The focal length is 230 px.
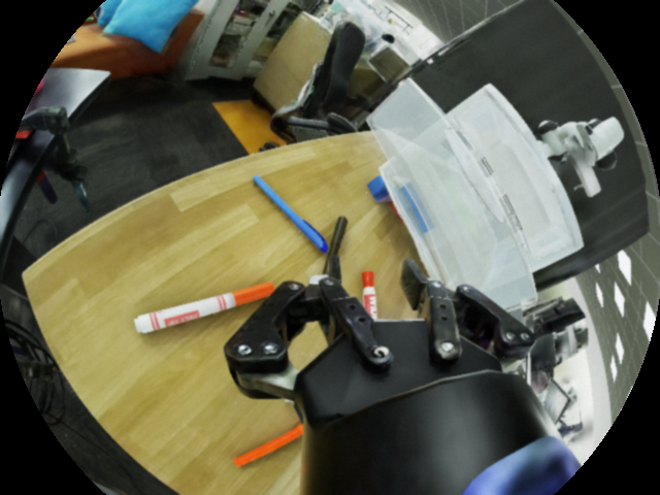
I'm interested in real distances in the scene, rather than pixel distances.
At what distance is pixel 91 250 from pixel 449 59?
1.561 metres

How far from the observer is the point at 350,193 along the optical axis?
0.401 m

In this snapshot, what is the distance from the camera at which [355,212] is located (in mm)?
386

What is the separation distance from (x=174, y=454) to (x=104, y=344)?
0.110m

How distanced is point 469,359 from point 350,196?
1.156 feet

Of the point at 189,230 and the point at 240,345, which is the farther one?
the point at 189,230

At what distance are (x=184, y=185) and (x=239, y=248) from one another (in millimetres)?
100

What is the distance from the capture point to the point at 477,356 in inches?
2.85

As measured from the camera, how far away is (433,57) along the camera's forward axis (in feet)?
2.963

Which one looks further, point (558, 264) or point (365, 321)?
point (558, 264)

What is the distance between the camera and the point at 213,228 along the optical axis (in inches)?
8.79

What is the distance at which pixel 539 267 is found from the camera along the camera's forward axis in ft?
0.756

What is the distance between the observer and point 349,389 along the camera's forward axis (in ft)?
0.207

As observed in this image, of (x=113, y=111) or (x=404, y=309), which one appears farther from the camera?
(x=113, y=111)

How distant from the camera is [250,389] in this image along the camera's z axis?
0.243ft

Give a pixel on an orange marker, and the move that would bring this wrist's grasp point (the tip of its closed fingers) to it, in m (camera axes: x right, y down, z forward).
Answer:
(276,441), offset (-0.079, 0.167, -0.013)

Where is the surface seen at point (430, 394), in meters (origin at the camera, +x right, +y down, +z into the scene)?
(0.020, 0.029, 0.036)

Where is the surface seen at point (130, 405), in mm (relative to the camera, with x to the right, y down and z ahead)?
(-163, 130, 104)

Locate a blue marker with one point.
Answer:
[275,200]
